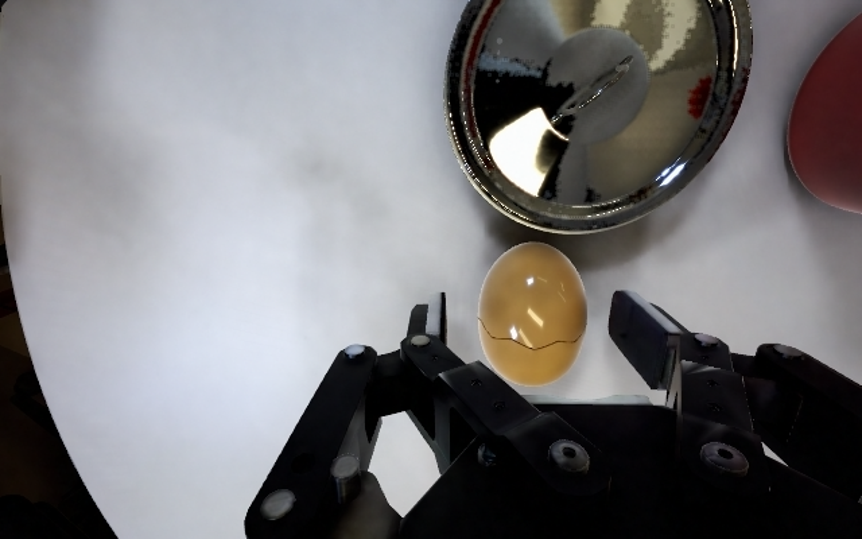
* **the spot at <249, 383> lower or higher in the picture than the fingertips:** Lower
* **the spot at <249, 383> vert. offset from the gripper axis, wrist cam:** Down 6.0 cm
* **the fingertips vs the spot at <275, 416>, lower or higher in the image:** Higher
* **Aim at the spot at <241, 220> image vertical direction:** Up
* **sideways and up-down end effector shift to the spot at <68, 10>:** Left 18.5 cm, up 11.6 cm
